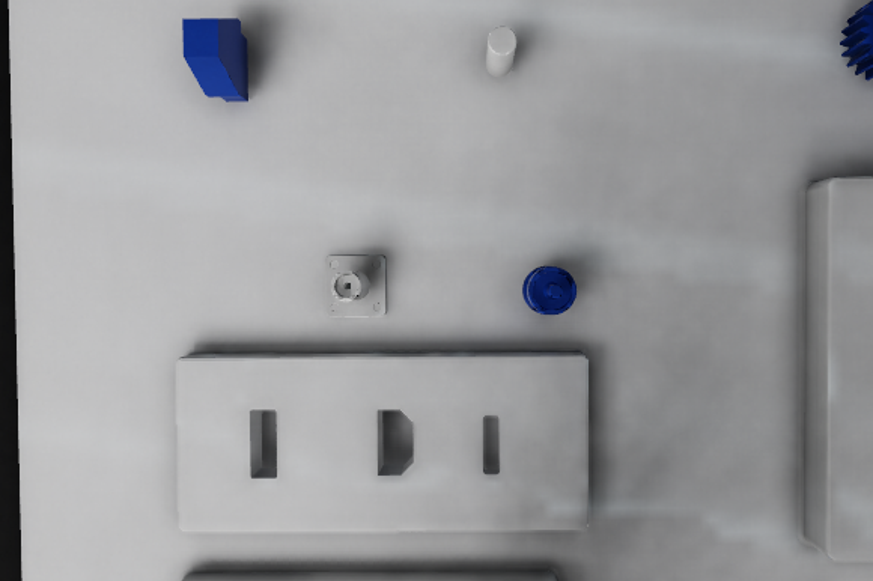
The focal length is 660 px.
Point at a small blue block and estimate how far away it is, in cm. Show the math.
Location: (214, 59)
Opposite edges: (215, 18), (215, 97)
Apparent span = 97 - 18 = 79 px
True span ≈ 2.2 cm
Depth = focal length × true span / apparent span = 660 × 2.2 / 79 = 18.4 cm
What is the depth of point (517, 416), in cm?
18.7
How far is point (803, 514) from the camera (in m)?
0.194
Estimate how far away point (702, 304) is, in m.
0.194
